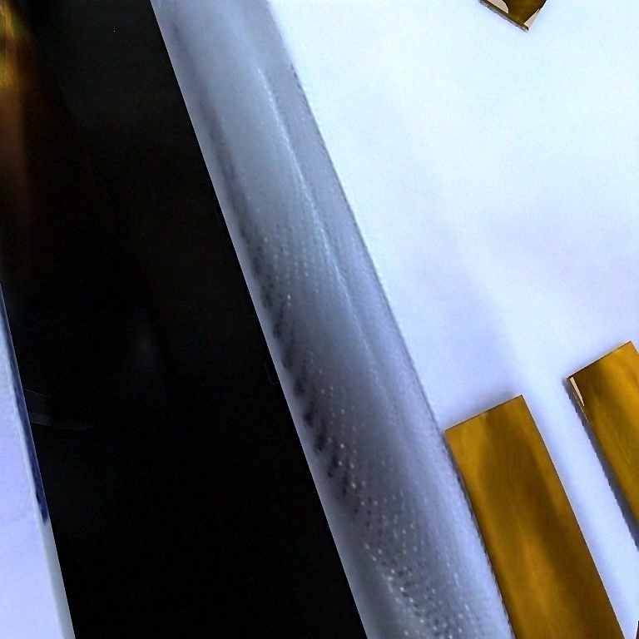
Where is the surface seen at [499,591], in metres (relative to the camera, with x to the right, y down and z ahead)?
(0.058, 0.088, 0.164)

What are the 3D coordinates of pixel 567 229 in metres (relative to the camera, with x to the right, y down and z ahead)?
(0.101, -0.037, 0.205)

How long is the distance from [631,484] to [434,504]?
0.231ft

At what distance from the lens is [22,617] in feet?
1.312

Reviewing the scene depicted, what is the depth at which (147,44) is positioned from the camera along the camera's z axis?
1.074 metres

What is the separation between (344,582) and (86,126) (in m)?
0.979

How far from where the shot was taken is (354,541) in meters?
0.176

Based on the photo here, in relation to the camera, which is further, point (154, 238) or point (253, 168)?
point (154, 238)

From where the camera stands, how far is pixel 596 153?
217 mm

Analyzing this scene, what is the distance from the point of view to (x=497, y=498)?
168 millimetres

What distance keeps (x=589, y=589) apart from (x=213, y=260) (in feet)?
2.887

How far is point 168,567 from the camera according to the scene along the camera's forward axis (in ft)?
2.685

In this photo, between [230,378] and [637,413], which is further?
[230,378]

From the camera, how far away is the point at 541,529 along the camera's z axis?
0.166 metres

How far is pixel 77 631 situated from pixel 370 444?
0.841 meters

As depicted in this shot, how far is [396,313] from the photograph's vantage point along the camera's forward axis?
0.184m

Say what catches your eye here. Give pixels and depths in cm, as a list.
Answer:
- yellow fabric strip (549, 536): 16.5 cm

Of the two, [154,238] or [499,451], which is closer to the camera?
[499,451]
